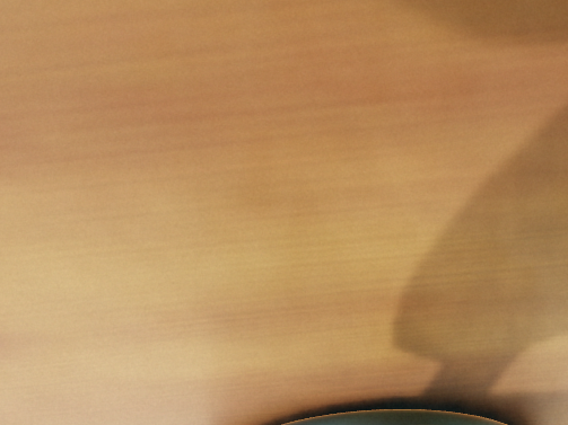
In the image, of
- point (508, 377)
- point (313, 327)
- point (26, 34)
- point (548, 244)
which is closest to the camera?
point (26, 34)

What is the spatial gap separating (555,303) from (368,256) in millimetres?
36

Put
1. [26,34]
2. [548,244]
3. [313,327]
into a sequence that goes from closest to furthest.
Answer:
[26,34] → [548,244] → [313,327]

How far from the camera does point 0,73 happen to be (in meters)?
0.090

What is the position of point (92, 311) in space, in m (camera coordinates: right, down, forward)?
(-0.031, 0.016, 0.136)

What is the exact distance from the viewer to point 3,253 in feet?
0.394

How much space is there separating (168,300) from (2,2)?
0.063m

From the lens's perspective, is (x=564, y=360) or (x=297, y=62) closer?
(x=297, y=62)

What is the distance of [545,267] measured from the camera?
5.08 inches

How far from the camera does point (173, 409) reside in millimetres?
174

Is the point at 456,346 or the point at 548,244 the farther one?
the point at 456,346

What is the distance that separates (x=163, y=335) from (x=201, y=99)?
62 millimetres

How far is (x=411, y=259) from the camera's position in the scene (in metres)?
0.126

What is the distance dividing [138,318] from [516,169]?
66mm

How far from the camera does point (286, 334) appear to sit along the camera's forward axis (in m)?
0.145

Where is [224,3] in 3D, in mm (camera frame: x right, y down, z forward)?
(-6, -21, 83)

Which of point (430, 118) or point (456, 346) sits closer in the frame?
point (430, 118)

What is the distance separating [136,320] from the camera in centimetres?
13.9

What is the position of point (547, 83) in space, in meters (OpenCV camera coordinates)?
(0.029, -0.014, 0.094)

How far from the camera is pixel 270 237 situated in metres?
0.119

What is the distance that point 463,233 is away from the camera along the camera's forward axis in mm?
120

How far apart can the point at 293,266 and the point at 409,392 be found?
5.8 cm

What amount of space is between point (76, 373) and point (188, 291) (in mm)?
39
